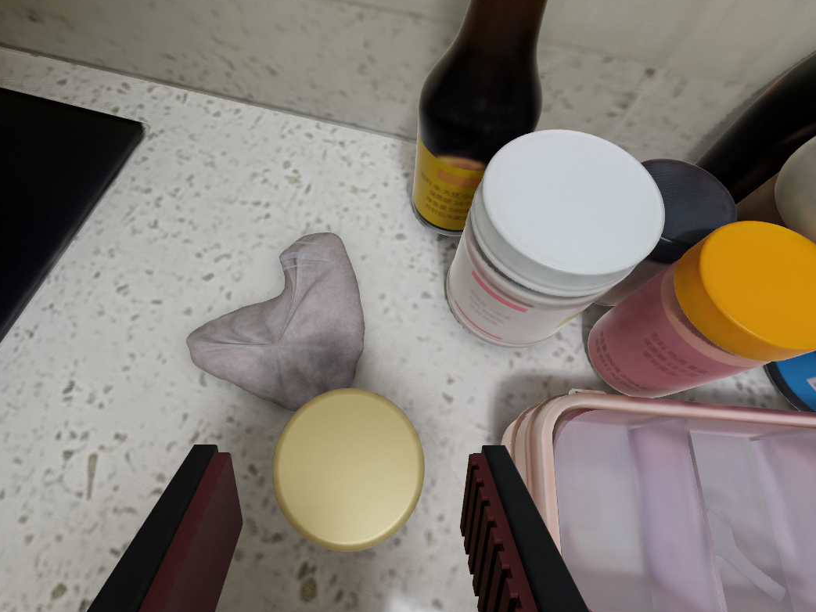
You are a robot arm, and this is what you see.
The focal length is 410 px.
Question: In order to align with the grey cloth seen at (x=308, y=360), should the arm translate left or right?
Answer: left

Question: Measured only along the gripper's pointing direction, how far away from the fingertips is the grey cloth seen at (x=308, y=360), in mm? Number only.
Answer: 167

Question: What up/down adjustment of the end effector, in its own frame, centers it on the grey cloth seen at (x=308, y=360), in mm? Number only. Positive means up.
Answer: -71

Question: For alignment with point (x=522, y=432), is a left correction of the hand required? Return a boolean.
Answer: false

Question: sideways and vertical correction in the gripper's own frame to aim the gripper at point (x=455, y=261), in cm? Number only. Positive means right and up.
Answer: 6.1, -1.4

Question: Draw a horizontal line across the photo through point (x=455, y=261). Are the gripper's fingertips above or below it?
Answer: below

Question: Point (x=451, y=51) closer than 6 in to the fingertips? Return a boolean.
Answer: false

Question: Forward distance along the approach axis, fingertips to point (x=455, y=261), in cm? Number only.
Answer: 20.1

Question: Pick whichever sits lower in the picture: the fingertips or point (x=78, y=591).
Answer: point (x=78, y=591)

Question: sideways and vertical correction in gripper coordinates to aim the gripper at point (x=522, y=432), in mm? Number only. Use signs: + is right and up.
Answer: 88, -86

